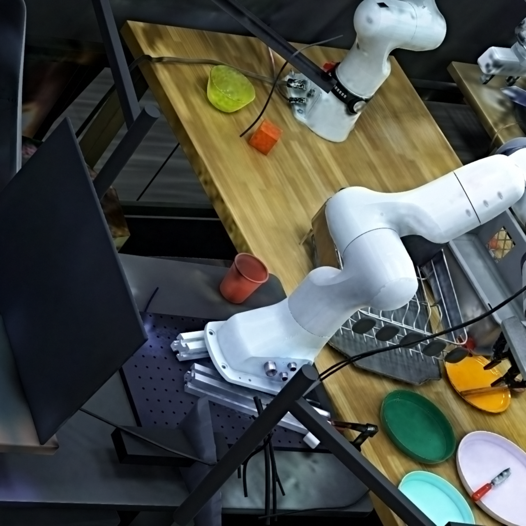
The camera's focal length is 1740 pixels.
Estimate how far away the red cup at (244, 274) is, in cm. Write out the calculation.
Real size ~ 10.4 cm
Opposite edges: (223, 296), (259, 259)
Size in pixels = sqrt((259 - 223)**2 + (296 - 259)**2) = 52 px
Depth = focal length * real size / size in pixels = 1740 * 10.4 / 52 = 348.0 cm
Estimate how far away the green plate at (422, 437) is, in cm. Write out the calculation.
Real size ~ 18.1 cm
Opposite edges: (386, 396), (447, 458)
Size in pixels = sqrt((447 - 386)**2 + (458 - 396)**2) = 87 px
Depth = focal length * real size / size in pixels = 1740 * 18.1 / 87 = 362.0 cm
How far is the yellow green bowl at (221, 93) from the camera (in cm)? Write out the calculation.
Real size ~ 11.4 cm
Opposite edges: (210, 71), (244, 105)
Size in pixels = sqrt((244 - 210)**2 + (105 - 71)**2) = 48 px
Depth = focal length * real size / size in pixels = 1740 * 11.4 / 48 = 413.2 cm
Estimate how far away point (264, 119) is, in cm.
403.4
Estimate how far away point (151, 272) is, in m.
3.441
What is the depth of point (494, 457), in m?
3.725
